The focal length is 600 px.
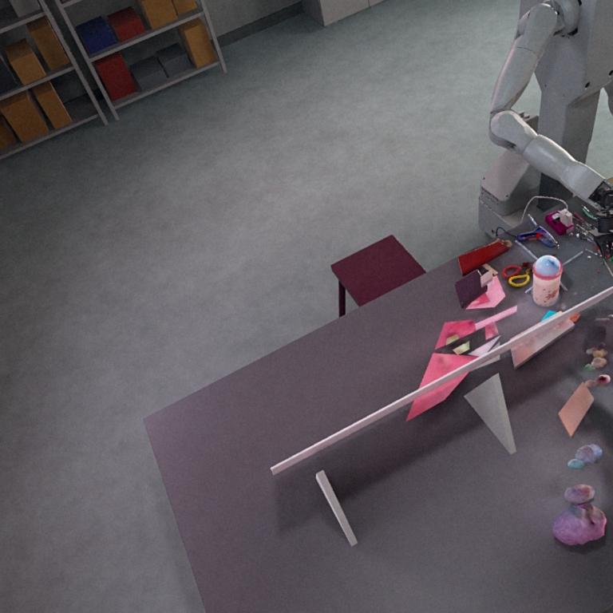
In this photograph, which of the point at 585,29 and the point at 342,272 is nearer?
the point at 585,29

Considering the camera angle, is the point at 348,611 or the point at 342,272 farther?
the point at 342,272

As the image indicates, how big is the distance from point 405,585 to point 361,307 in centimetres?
99.8

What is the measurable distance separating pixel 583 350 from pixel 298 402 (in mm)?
967

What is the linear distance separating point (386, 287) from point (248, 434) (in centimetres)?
98.9

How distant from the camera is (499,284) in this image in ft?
7.285

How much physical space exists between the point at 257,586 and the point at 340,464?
0.430 m

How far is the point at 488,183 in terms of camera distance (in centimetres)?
309.6

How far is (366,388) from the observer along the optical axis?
206.0 centimetres

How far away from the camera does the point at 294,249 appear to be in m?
3.606

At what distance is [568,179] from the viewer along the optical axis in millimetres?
2077

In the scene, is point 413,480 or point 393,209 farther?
point 393,209

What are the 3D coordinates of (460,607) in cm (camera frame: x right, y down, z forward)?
(40.7, 79.2, 158.2)

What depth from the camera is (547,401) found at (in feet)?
6.224

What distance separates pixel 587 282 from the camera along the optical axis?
214.9 cm

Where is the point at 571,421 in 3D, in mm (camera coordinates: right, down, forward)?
(803, 349, 1817)

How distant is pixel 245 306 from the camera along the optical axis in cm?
339.3

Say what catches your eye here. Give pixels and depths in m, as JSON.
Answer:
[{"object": "red pouch", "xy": [468, 260], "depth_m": 2.295}, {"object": "cream cylindrical container", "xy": [547, 296], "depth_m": 2.074}, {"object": "dark purple block", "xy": [469, 292], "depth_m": 2.184}, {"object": "pink paper scrap", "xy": [450, 327], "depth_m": 2.142}]
